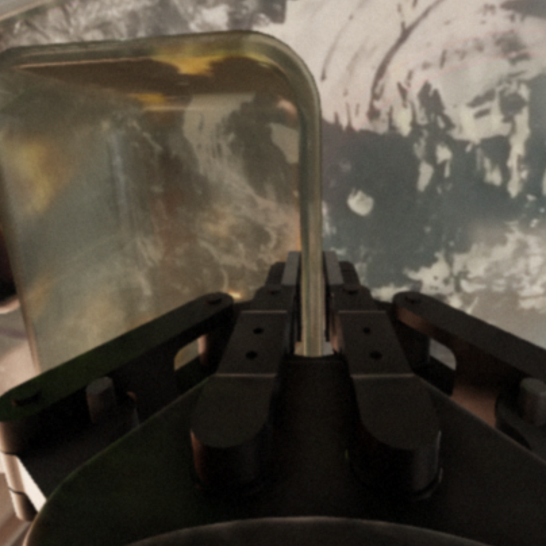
Guess how far pixel column 123, row 433 is from the lens.
~0.082 metres.

Guess how far pixel column 235, row 364 is from the lens.
~0.076 metres.

Guess how far pixel column 270, row 368 is from the lens.
~0.074 metres.

Guess how far pixel column 348, row 295 is from the lens.
~0.111 metres.

